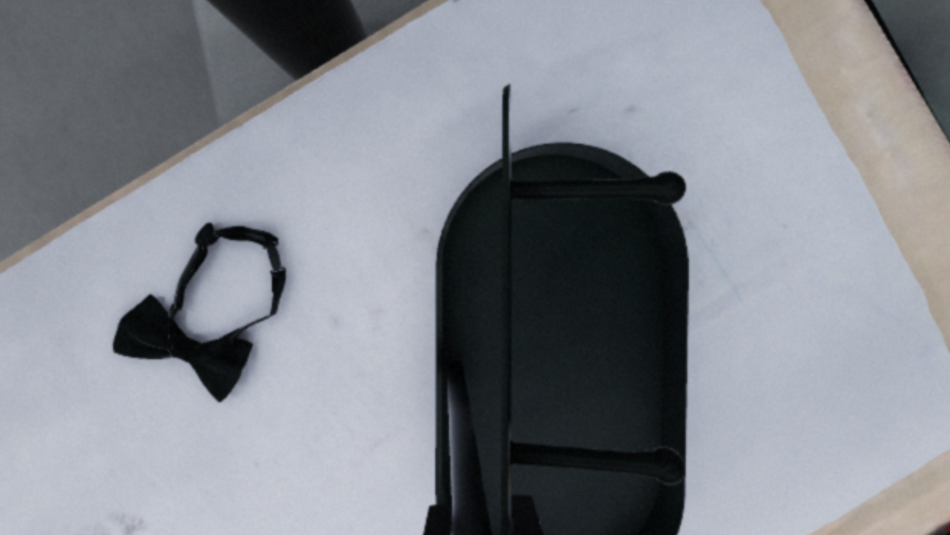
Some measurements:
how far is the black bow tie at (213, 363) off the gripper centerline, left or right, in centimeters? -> left by 19.4 centimeters
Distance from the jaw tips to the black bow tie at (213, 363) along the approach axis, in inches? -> 6.9 inches
